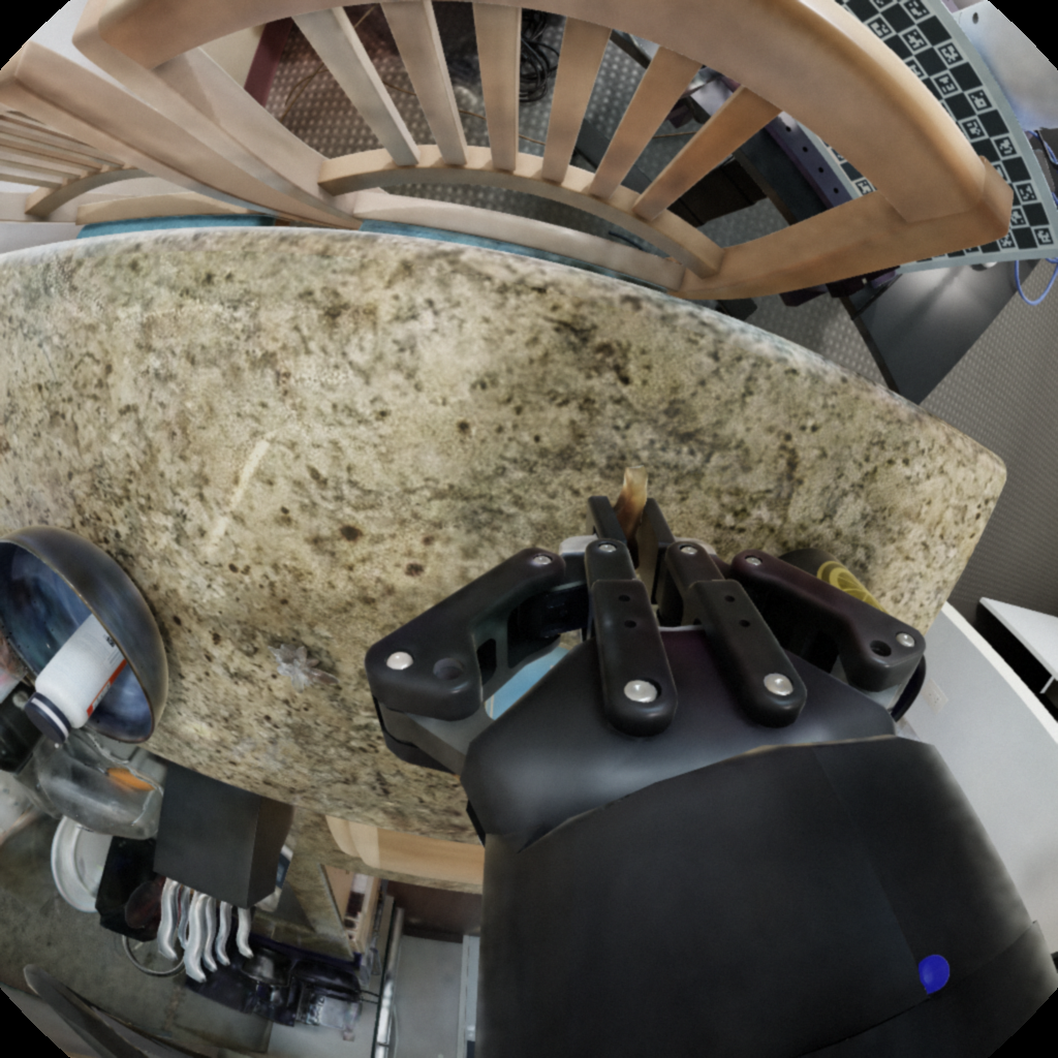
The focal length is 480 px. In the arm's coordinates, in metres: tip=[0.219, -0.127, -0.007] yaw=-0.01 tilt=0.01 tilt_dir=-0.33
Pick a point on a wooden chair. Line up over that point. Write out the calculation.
Wooden chair: pixel (879, 123)
Where the gripper would land: (595, 458)
Offset right in the picture ≈ 0.113 m
Offset up in the picture ≈ 0.177 m
Picture right, in the arm's axes = (cos(yaw), sin(yaw)) = (cos(-0.01), sin(-0.01)) = (1.000, -0.010)
Picture up, in the arm's axes = (-sin(yaw), cos(yaw)) = (0.010, 1.000)
Move = offset right × picture right + offset up × picture up = 0.113 × (1.000, -0.010) + 0.177 × (0.010, 1.000) = (0.115, 0.176) m
New position = tip + move = (0.219, -0.127) + (0.115, 0.176) = (0.334, 0.049) m
Distance to move = √(0.115² + 0.176²) = 0.210 m
Already lined up (within 0.02 m)? 0.210 ≥ 0.02, so no
